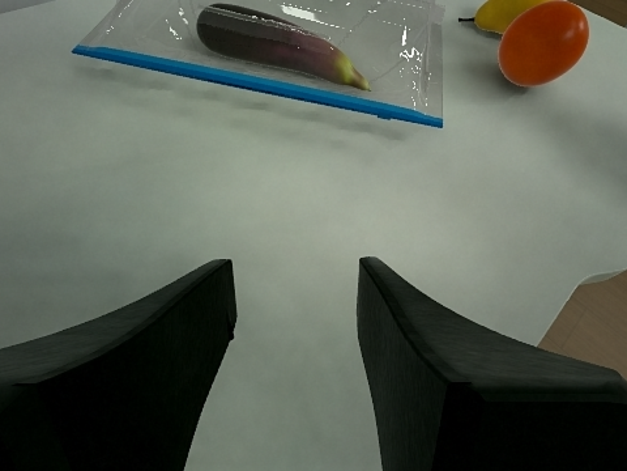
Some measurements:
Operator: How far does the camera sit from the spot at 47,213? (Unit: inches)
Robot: 9 in
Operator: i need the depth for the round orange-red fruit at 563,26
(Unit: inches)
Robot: 12 in
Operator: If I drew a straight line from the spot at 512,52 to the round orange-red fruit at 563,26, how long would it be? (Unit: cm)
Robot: 4 cm
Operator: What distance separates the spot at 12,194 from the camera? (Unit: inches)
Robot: 10 in
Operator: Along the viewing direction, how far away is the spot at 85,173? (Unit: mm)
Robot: 261 mm
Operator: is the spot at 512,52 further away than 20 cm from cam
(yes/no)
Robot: yes
